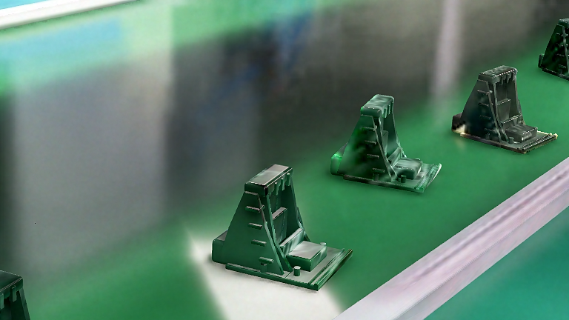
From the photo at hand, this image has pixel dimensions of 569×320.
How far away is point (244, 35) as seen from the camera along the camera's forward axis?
1235mm

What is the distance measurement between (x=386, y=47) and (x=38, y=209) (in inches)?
22.21

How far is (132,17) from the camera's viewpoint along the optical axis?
4.229 ft

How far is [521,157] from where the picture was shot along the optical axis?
896 mm

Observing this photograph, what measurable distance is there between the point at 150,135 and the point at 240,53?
279 mm

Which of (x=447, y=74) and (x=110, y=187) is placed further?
(x=447, y=74)

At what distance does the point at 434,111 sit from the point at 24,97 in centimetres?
36.0

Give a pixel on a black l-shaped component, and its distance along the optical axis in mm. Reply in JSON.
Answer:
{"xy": [489, 124], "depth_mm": 917}

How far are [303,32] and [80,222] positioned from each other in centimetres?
58.3

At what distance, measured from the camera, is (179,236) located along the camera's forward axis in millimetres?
717

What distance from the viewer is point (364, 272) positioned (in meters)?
0.680

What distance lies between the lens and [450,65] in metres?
1.156

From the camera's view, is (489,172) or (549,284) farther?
(489,172)

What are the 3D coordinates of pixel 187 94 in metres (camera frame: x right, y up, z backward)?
(-0.087, 0.059, -1.013)

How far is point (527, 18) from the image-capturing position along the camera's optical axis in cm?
139.3

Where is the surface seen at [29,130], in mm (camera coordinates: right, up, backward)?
(-203, 23, -896)

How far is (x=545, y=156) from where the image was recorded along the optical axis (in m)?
0.900

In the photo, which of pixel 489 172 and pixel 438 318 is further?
pixel 489 172
